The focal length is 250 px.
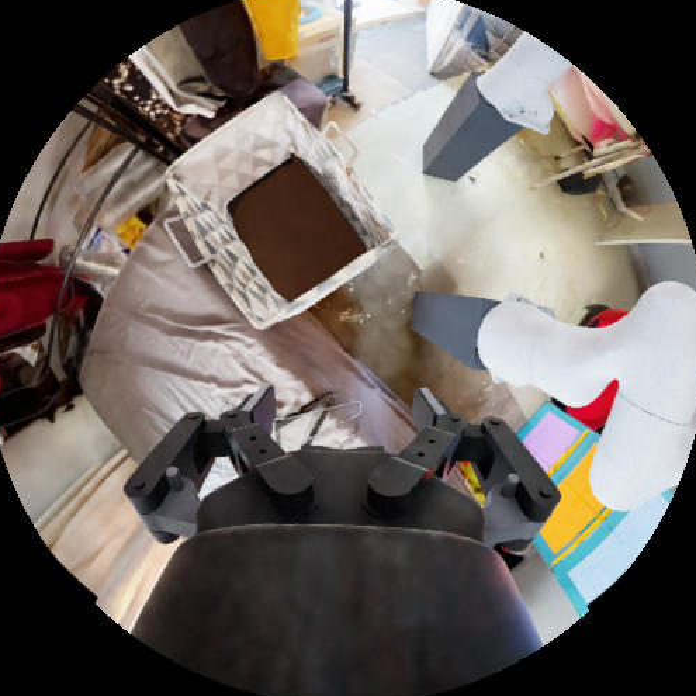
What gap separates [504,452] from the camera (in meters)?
0.074

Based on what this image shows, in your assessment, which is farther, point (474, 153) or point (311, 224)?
point (474, 153)

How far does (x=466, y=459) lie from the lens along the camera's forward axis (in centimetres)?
9.8

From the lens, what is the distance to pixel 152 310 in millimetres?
533

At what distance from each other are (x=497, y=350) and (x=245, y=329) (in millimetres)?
538

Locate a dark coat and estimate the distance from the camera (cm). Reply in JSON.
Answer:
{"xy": [236, 85], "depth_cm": 26.4}

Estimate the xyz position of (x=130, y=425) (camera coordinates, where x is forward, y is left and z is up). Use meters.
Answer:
(0.625, 0.787, -0.284)

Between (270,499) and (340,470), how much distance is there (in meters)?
0.025

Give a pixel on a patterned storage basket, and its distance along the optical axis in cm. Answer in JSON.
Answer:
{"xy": [210, 175], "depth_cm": 35.9}

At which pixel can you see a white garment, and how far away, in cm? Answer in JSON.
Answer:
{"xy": [201, 107], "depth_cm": 30.2}

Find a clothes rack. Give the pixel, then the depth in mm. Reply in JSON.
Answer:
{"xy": [176, 151], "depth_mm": 393}

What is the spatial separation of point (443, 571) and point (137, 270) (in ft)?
2.675

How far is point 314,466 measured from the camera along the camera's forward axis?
75 millimetres

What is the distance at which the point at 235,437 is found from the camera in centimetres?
7.7

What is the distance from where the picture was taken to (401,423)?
0.832 m

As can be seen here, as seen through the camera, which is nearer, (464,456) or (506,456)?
(506,456)

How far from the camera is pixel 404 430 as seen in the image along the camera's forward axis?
805 millimetres

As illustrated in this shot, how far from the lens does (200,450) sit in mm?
93

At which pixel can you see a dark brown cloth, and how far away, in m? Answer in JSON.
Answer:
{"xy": [284, 242], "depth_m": 0.505}

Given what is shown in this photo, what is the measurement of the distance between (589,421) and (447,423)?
1250 mm

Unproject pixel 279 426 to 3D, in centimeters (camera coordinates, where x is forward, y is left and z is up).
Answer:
(62.5, 18.4, -21.1)

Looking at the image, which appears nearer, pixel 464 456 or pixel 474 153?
pixel 464 456
